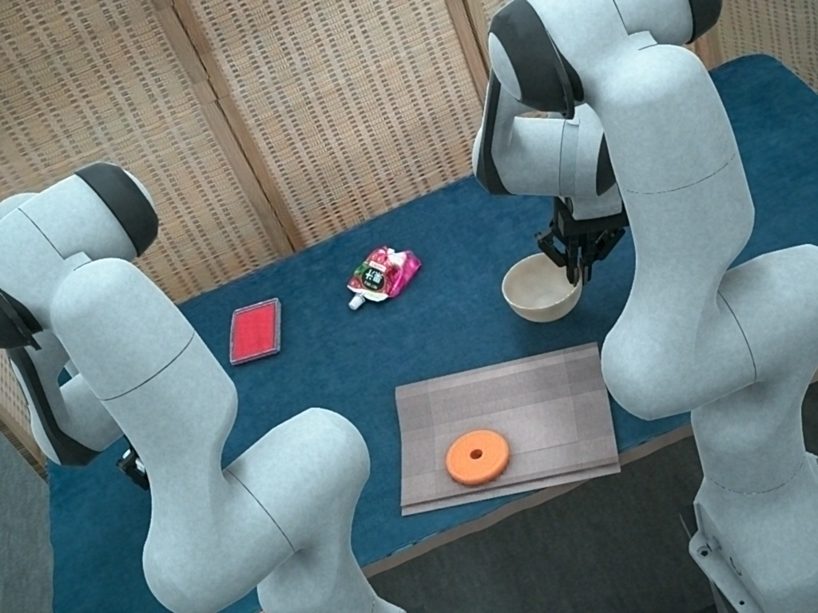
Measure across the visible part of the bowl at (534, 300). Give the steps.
True size ≈ 11.7 cm
Edge pixels: (504, 276), (578, 299)
Size in pixels = √((578 - 504)² + (299 - 276)²) = 77 px
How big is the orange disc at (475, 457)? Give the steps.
True size ≈ 8.6 cm
Edge pixels: (447, 467), (507, 447)
Size in pixels = √((507 - 447)² + (467 - 447)²) = 63 px
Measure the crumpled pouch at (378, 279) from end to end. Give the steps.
True size ≈ 11.1 cm
Edge pixels: (361, 299), (407, 249)
Size in pixels = √((407 - 361)² + (299 - 249)²) = 68 px
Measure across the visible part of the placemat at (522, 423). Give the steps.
True size ≈ 29.6 cm
Edge pixels: (402, 448), (610, 406)
Size in pixels = √((610 - 402)² + (448 - 406)²) = 212 px
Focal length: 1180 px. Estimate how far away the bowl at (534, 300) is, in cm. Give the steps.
Distance = focal length · true size / size in pixels = 1180 · 11.7 / 77 = 179.3 cm
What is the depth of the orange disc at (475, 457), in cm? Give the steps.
Distance = focal length · true size / size in pixels = 1180 · 8.6 / 63 = 161.1 cm
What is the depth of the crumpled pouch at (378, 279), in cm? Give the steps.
Distance = focal length · true size / size in pixels = 1180 · 11.1 / 68 = 192.6 cm
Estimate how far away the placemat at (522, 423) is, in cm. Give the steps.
Distance = focal length · true size / size in pixels = 1180 · 29.6 / 212 = 164.8 cm
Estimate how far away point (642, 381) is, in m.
1.109
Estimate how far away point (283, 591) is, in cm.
123.0
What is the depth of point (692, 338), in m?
1.087
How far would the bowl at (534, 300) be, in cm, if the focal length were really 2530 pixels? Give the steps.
Distance = focal length · true size / size in pixels = 2530 · 11.7 / 77 = 384.4 cm
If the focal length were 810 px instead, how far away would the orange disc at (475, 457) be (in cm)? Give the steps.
Distance = focal length · true size / size in pixels = 810 · 8.6 / 63 = 110.6 cm
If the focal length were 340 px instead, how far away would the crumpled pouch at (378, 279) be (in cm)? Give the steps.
Distance = focal length · true size / size in pixels = 340 · 11.1 / 68 = 55.5 cm
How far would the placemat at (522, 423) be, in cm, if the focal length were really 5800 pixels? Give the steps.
Distance = focal length · true size / size in pixels = 5800 · 29.6 / 212 = 809.8 cm
